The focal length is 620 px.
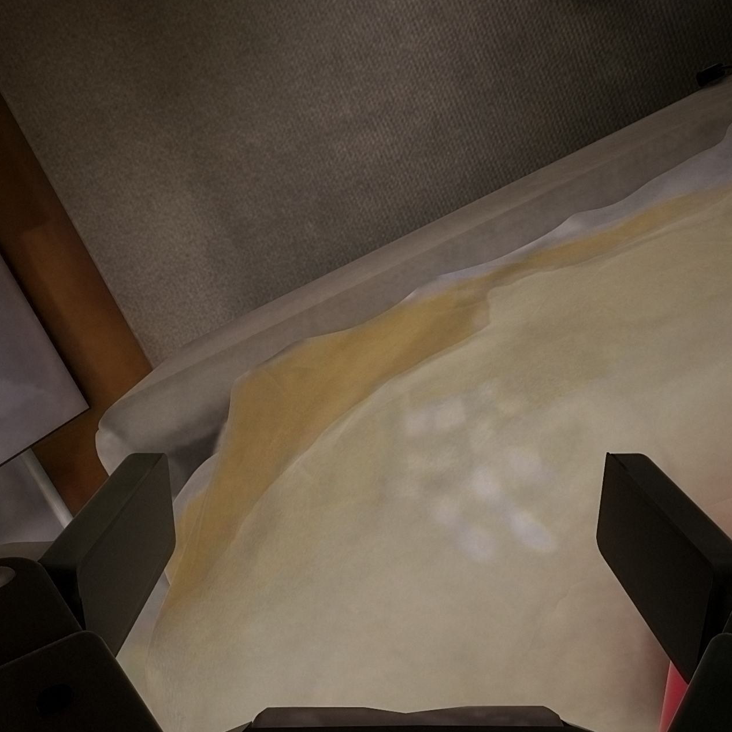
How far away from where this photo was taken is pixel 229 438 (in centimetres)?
37.1

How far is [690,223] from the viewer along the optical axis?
31.5cm

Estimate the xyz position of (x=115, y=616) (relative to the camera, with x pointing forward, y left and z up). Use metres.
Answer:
(0.096, 0.039, -0.039)

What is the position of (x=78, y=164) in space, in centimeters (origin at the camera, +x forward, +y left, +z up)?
(87.5, 40.5, 28.3)

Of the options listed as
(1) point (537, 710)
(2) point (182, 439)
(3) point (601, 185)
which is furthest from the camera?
(2) point (182, 439)

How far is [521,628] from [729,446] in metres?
0.107

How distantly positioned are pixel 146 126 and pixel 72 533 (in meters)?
0.888

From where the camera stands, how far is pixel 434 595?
9.82 inches

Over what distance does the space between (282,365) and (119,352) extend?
0.589 metres

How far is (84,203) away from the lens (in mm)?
887

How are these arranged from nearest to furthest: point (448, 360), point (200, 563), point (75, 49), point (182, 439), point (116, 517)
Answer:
point (116, 517) → point (200, 563) → point (448, 360) → point (182, 439) → point (75, 49)

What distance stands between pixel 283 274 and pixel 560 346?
67.3 centimetres

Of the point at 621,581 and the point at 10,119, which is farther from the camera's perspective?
the point at 10,119

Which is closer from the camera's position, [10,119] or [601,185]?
[601,185]

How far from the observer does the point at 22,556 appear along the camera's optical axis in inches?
3.55

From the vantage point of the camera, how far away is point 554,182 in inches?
19.80

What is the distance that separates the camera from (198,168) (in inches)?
34.35

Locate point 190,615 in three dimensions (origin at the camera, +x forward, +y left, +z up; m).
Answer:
(0.276, 0.078, -0.111)

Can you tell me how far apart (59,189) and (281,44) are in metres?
0.372

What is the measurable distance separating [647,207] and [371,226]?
530 millimetres

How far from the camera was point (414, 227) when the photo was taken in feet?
2.901

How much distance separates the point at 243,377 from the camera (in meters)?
0.444

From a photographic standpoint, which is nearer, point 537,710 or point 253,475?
point 537,710
